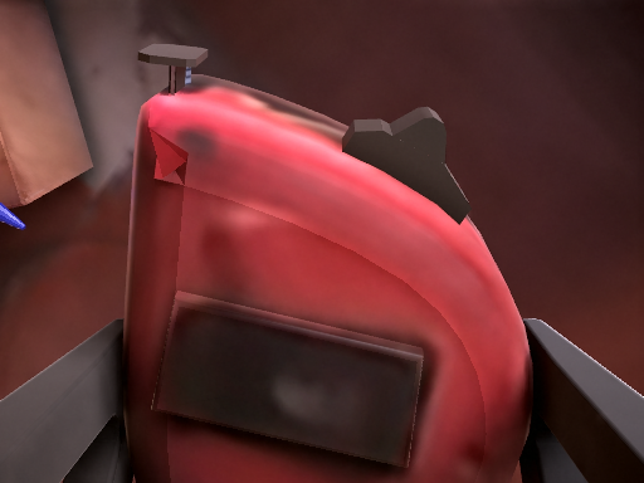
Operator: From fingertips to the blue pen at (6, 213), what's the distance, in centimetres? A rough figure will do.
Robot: 12
